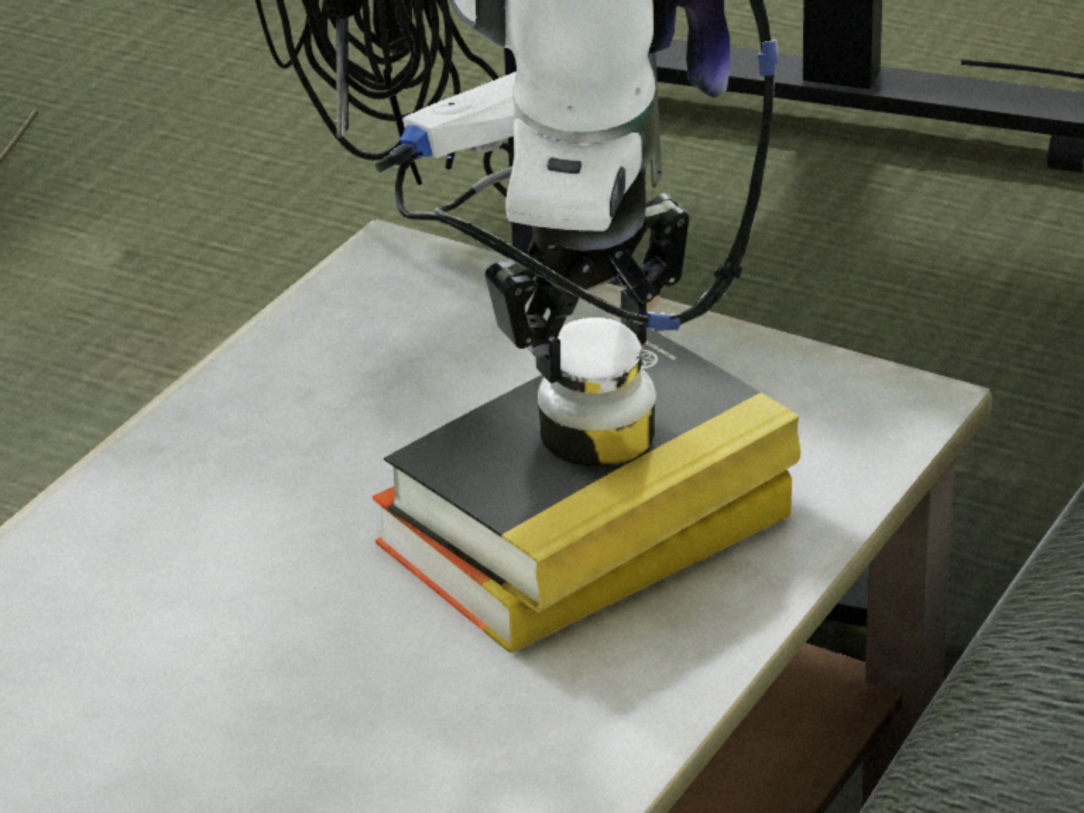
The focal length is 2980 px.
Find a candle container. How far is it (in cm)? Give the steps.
Position in the image: (603, 418)
Endpoints: (540, 426), (654, 414)
Size in pixels = sqrt((654 - 540)^2 + (426 - 414)^2) = 115 px
True size: about 7.8 cm
Distance from the camera = focal length * true size / size in pixels = 2980 * 7.8 / 115 = 202.1 cm
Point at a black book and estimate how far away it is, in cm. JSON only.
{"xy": [522, 530], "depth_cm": 195.2}
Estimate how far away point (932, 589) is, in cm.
228.8
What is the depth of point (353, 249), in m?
2.43
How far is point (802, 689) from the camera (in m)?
2.35
